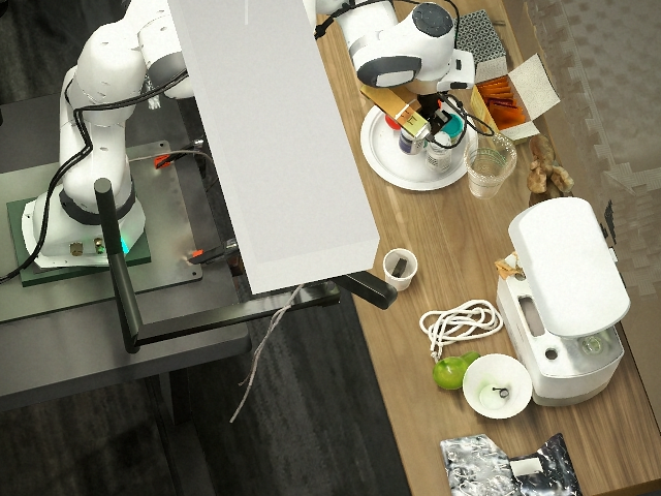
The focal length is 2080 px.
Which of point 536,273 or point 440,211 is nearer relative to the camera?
point 536,273

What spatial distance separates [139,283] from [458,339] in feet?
1.933

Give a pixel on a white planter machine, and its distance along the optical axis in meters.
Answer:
[561,253], 3.471 meters

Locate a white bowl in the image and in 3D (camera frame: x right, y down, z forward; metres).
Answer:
(484,369), at (0.272, 0.214, 3.671)

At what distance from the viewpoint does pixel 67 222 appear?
3.709m

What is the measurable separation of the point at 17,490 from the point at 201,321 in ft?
4.879

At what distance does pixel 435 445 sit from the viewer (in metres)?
3.637

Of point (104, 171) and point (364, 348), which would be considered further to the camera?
point (364, 348)

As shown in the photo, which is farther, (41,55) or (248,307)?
(41,55)

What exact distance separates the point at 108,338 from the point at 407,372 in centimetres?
54.4

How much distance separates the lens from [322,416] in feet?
15.760

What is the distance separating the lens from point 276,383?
190.43 inches

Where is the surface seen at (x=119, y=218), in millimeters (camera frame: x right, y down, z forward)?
(-375, -52, 3697)

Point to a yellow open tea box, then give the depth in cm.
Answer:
[535,88], 386.0 cm

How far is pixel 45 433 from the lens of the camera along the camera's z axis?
187.40 inches

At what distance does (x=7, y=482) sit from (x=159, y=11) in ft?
5.868

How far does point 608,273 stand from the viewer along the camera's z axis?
135.77 inches

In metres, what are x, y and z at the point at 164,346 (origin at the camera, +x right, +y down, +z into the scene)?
(-0.299, 0.178, 3.759)

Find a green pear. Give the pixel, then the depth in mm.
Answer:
(452,378), 3636 mm

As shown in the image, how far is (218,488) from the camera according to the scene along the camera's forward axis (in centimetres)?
471.5

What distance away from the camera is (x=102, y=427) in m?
4.772

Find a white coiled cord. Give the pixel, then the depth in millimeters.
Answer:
(455, 311), 3732 millimeters
